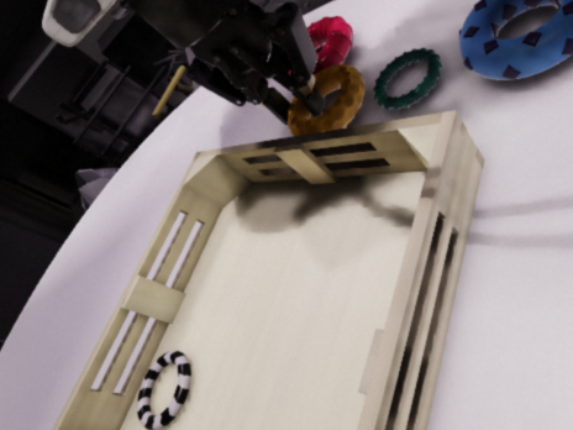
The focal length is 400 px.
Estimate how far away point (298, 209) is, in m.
0.356
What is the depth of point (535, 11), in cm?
31.1
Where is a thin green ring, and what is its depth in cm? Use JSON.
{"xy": [436, 68], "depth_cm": 33.1}
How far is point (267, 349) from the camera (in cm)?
30.0
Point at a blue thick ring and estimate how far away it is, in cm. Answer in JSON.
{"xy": [548, 43], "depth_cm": 25.7}
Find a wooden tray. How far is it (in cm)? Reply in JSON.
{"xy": [353, 214], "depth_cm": 31.5}
